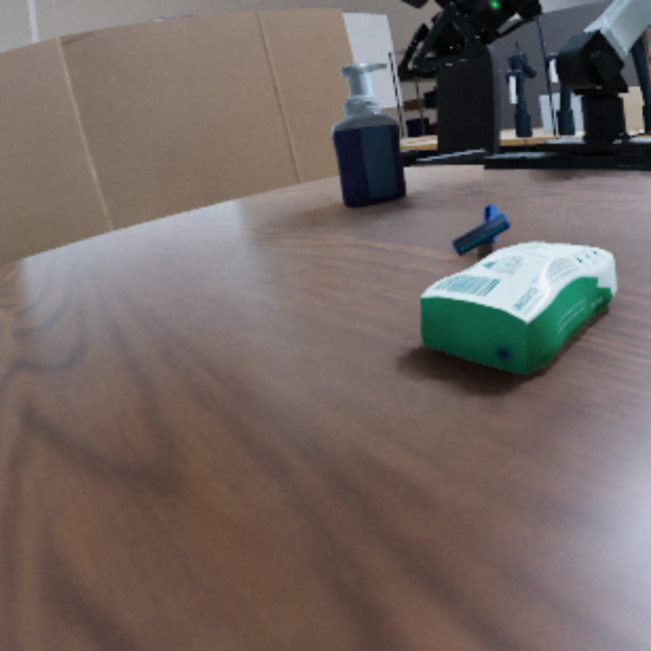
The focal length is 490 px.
0.2 m of clearance, enough for the pump bottle located at <373, 146>? (Y/N)
Y
